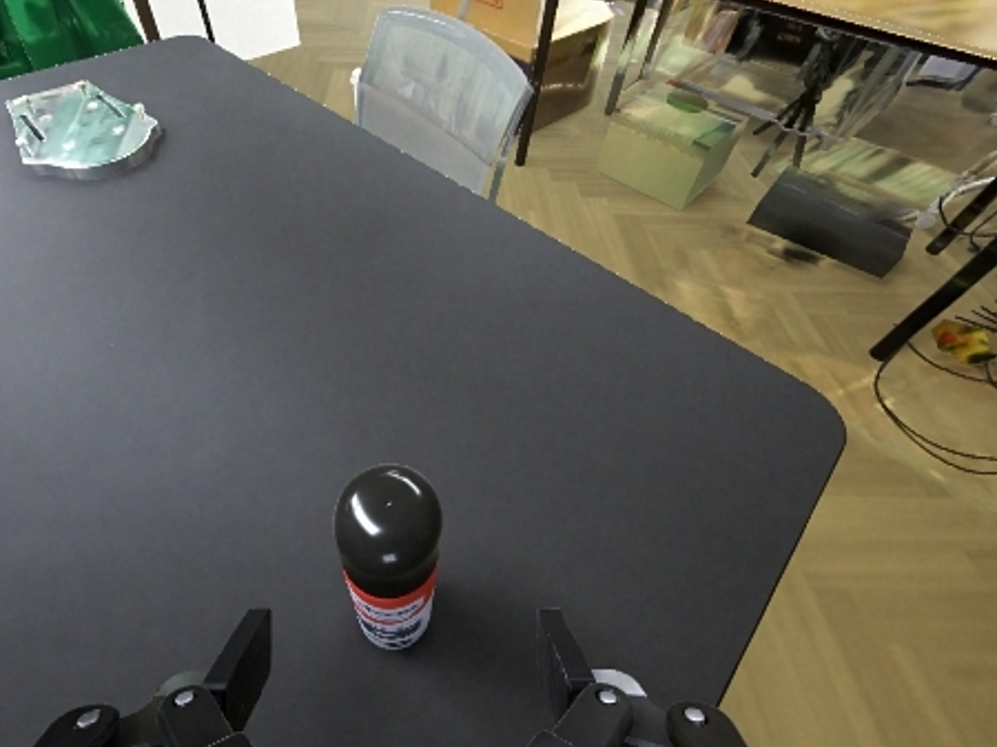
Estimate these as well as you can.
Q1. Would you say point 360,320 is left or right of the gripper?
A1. left

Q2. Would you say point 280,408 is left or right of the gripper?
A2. left

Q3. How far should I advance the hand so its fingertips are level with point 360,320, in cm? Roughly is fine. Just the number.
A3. 37

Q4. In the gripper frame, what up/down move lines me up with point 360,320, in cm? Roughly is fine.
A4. up 11

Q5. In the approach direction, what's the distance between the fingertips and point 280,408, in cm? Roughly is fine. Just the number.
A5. 30

